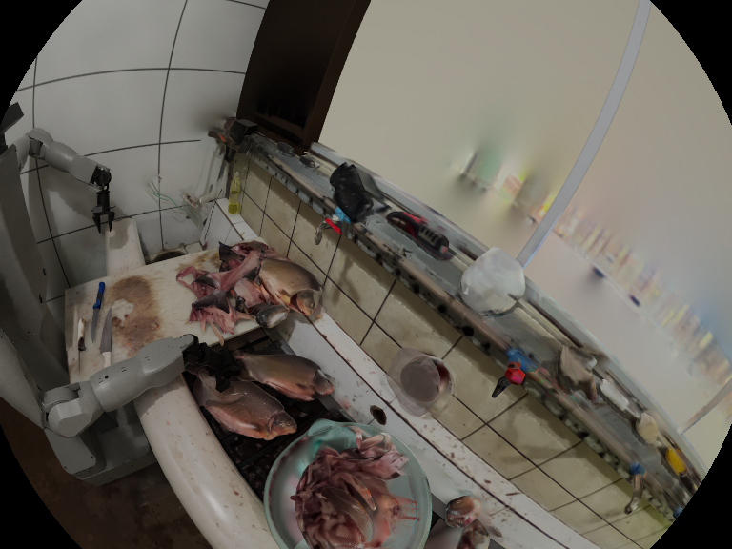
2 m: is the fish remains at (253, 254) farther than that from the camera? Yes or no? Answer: No.
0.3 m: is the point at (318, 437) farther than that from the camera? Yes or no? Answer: Yes.
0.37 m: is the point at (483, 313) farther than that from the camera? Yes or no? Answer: Yes.
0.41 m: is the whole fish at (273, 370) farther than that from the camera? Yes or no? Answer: Yes.
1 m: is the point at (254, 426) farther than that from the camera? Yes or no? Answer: No.
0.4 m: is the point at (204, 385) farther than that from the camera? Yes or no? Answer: Yes.
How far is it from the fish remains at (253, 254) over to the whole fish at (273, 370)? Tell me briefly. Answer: I get 0.504 m.
